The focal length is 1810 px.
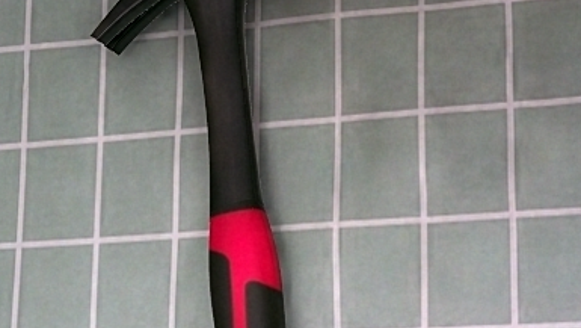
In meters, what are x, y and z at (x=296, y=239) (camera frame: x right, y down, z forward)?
(0.003, 0.032, 0.781)

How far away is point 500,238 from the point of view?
0.75 m

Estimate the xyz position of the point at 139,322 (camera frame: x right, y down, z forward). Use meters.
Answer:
(-0.067, 0.070, 0.800)

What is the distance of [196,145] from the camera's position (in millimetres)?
809

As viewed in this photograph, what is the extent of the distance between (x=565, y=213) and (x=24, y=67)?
0.27 metres

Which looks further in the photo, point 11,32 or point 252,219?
point 11,32

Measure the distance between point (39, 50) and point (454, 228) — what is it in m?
0.22

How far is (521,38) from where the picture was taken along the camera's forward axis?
77.0 cm

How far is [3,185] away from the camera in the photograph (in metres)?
0.84

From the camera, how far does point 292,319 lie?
30.50 inches

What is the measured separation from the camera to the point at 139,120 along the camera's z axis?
82.2 cm

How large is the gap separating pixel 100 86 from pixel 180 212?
7.4 centimetres

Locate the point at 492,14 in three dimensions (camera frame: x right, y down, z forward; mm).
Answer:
(87, -64, 776)

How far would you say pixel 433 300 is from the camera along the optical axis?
75.6 centimetres

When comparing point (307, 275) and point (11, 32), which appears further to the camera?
point (11, 32)

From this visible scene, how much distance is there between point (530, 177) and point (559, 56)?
5.3 centimetres

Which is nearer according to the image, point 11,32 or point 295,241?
point 295,241

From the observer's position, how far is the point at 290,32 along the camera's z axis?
805 mm

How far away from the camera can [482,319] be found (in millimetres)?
748

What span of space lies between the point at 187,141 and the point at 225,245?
6.4 centimetres

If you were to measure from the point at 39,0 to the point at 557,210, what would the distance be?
269mm
